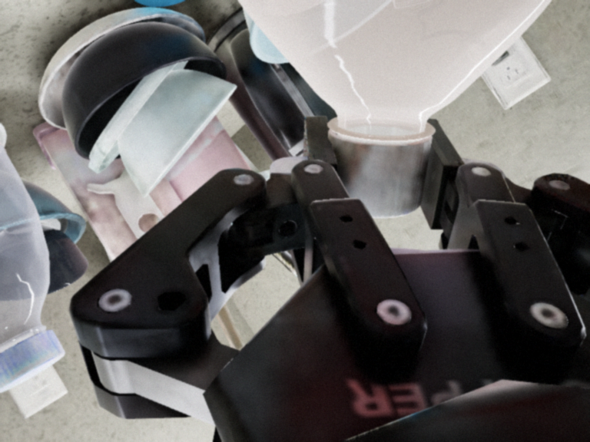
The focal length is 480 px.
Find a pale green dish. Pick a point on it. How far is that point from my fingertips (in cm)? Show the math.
Where the fingertips would meet: at (366, 144), depth ≈ 17.1 cm
Pale green dish: at (128, 109), depth ≈ 40.1 cm
Ahead = object depth - fingertip depth = 40.1 - 17.1 = 23.0 cm
Right of the fingertips ≈ -16.5 cm
Down from the fingertips ≈ -6.6 cm
Distance = √(ahead² + right² + down²) = √(23.0² + (-16.5)² + (-6.6)²) = 29.1 cm
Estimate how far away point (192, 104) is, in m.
0.43
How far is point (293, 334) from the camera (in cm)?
8.2
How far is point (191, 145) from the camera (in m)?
0.59
